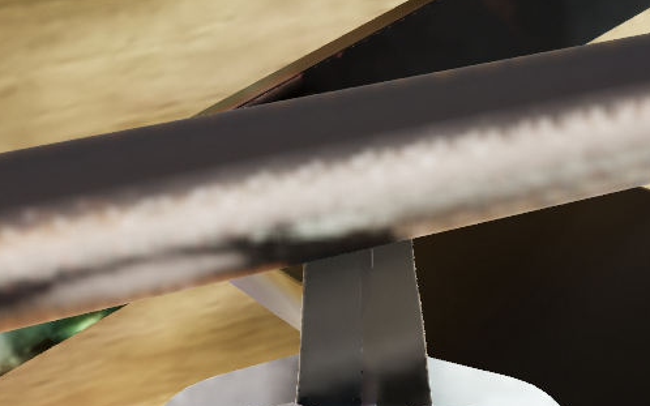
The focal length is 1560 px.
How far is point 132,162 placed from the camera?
136 millimetres

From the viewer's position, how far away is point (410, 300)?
0.464ft

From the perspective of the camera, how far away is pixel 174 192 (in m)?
0.14

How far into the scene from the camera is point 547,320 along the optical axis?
551 millimetres

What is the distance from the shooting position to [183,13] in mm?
1007

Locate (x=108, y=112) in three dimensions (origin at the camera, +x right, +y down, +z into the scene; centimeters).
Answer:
(-13.9, -5.8, 100.0)

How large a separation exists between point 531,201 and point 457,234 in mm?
505

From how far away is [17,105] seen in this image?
975 millimetres

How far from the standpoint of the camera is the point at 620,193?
625 millimetres

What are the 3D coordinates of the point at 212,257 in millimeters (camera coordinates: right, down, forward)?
(-10, 5, 137)

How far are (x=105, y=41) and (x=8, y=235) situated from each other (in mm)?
874

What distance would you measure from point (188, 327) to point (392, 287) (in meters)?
0.92

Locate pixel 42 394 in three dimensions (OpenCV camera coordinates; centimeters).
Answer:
(-18.5, 12.5, 101.7)

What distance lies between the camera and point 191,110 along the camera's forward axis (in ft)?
3.35

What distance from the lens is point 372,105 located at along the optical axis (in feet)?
0.48
